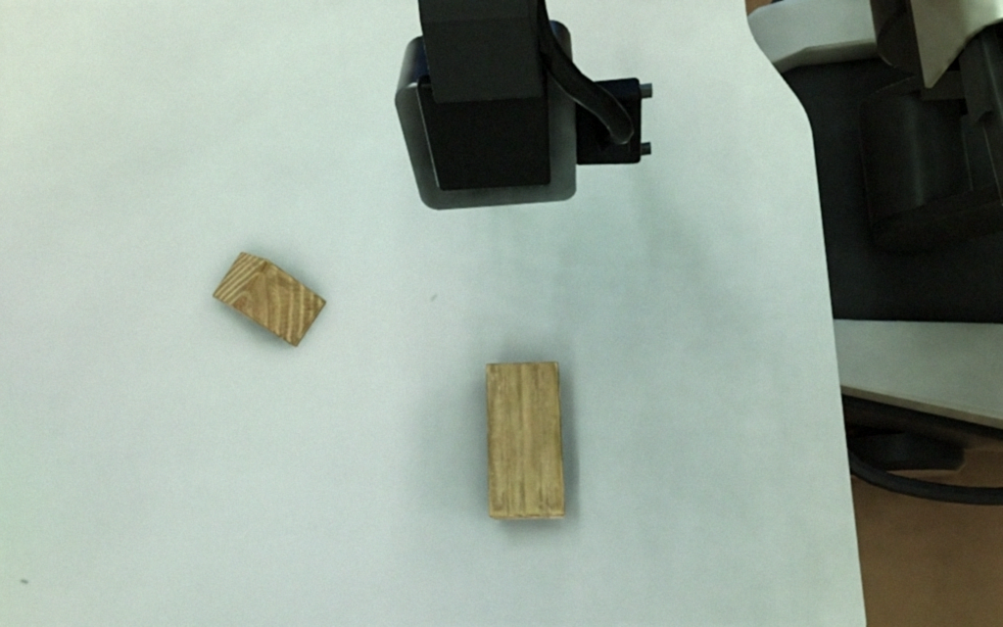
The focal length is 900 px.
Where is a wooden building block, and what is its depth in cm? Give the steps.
Pixel: (520, 403)
Opposite edges: (521, 362), (527, 519)
Apparent size = √((527 − 521)² + (519 − 362)²) = 157 px
Physical size ≈ 6.1 cm
Depth = focal length × physical size ÷ apparent size = 900 × 6.1 ÷ 157 = 35.0 cm
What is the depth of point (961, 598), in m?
1.045
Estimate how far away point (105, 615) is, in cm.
37.2
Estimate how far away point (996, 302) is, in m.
0.918
